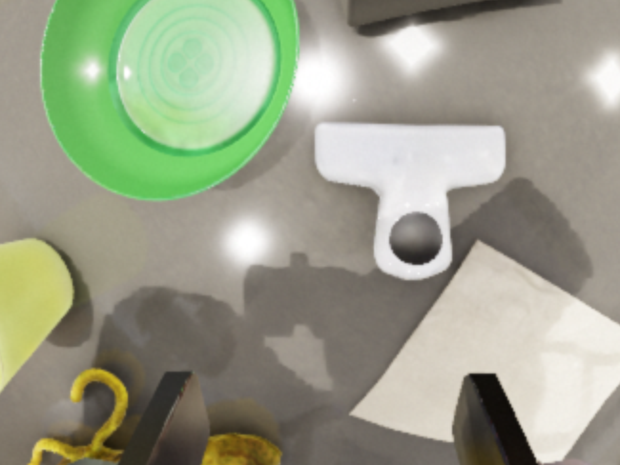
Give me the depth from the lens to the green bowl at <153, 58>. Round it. approximately 7 in
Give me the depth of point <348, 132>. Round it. approximately 7 in
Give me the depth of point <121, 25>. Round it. approximately 7 in
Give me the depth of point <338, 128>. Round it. approximately 7 in
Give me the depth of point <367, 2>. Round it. approximately 5 in
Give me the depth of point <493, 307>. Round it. approximately 8 in
